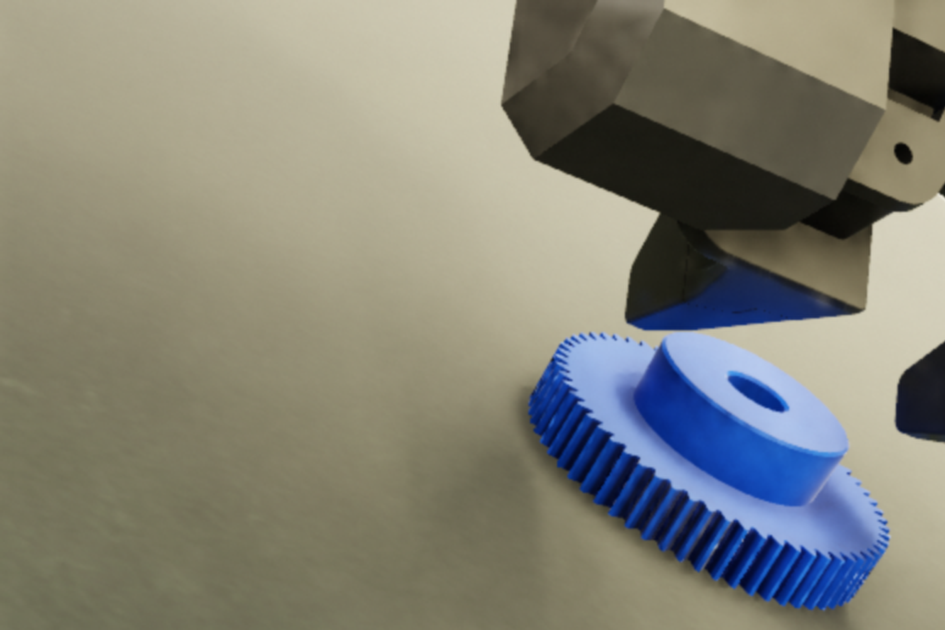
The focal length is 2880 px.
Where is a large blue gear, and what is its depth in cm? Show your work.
Pixel: (698, 486)
Endpoints: (552, 358), (882, 556)
Size in the image = √((882 - 552)² + (556 - 358)²) = 385 px
Actual size ≈ 6.2 cm
Distance = focal length · actual size / size in the image = 2880 · 6.2 / 385 = 46.4 cm
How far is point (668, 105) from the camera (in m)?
0.346
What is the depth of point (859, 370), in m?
0.582
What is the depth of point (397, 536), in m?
0.403
